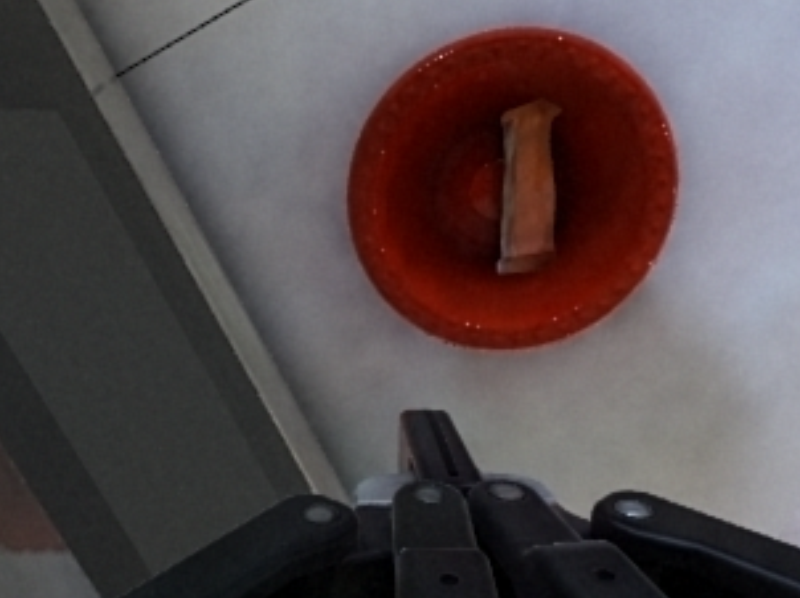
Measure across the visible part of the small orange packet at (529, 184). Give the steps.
True span ≈ 8.3 cm
Edges: (528, 272), (531, 103)
Span in pixels = √((531 - 528)² + (272 - 103)²) = 169 px
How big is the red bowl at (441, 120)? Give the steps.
True span ≈ 14.9 cm
Edges: (347, 189), (678, 189)
Span in pixels = 678 - 347 = 331 px
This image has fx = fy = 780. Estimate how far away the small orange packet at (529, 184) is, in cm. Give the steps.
Distance from the camera = focal length · true span / span in pixels = 780 · 8.3 / 169 = 38.3 cm
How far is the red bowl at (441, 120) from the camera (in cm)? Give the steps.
Distance from the camera = focal length · true span / span in pixels = 780 · 14.9 / 331 = 35.1 cm
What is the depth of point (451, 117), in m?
0.39
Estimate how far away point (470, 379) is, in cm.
44.6
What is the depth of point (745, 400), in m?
0.42
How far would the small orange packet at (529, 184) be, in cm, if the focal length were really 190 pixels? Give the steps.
Distance from the camera = focal length · true span / span in pixels = 190 · 8.3 / 169 = 9.3 cm
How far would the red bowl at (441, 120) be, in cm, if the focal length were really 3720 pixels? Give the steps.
Distance from the camera = focal length · true span / span in pixels = 3720 · 14.9 / 331 = 167.5 cm
